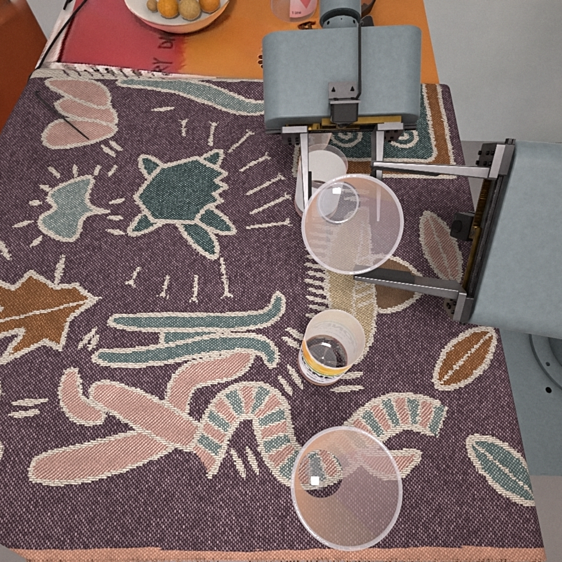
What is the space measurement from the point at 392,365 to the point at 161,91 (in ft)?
1.755

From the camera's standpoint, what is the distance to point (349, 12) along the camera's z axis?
409 millimetres

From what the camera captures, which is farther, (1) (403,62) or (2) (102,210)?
(2) (102,210)

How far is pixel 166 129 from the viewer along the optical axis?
2.055 feet

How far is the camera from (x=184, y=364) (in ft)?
1.615

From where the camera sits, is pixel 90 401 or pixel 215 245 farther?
pixel 215 245

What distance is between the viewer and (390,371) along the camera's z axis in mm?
492

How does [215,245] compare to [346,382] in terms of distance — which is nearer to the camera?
[346,382]

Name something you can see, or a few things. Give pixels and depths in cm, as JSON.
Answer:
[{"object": "frosted clear cup", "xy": [343, 215], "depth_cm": 46.2}, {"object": "small beige ball", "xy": [194, 5], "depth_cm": 70.8}]

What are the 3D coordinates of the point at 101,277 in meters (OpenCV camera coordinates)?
(-0.232, -0.005, 0.532)

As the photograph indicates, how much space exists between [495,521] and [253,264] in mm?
399

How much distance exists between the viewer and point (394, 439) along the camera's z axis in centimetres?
46.3

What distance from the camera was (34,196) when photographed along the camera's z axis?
57.0 cm

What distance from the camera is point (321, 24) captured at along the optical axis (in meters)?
0.426

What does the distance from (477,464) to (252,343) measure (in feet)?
0.945

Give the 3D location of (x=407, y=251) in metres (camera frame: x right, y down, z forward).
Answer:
(0.172, -0.041, 0.557)

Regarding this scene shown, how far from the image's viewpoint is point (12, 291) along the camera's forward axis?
523 millimetres

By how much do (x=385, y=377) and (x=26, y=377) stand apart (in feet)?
1.386
